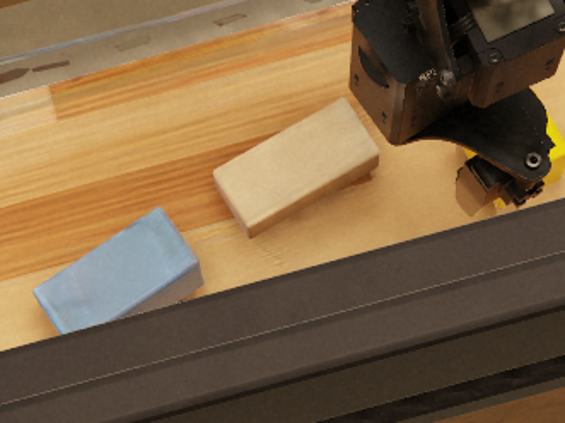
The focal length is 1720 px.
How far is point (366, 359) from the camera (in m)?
0.263
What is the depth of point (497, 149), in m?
0.579
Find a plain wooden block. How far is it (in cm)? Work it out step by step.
Position in the image: (311, 152)
Edge pixels: (228, 206), (365, 128)
Apparent span = sqrt((365 - 228)^2 + (206 - 128)^2) = 158 px
True span: about 6.3 cm
Depth = focal length * true span / apparent span = 1720 * 6.3 / 158 = 68.6 cm
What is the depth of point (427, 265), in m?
0.299
